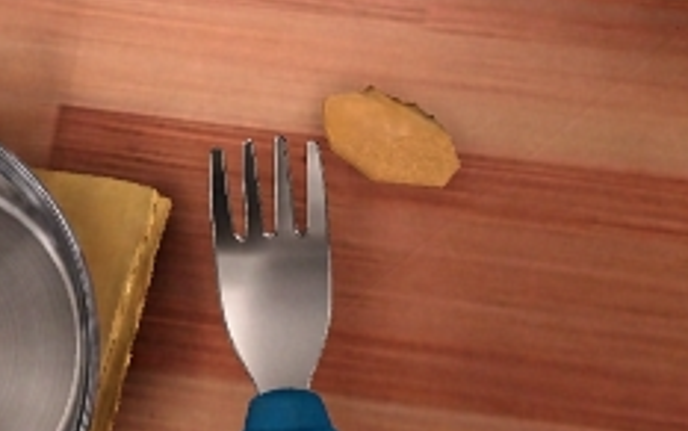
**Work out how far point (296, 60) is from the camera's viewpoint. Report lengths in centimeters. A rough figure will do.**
About 20 cm

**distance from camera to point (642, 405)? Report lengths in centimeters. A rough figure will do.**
About 19 cm

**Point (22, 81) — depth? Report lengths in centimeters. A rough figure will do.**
About 19 cm

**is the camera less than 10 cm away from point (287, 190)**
Nope

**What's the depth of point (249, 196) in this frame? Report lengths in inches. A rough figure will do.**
About 7 in

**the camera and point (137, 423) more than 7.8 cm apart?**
Yep

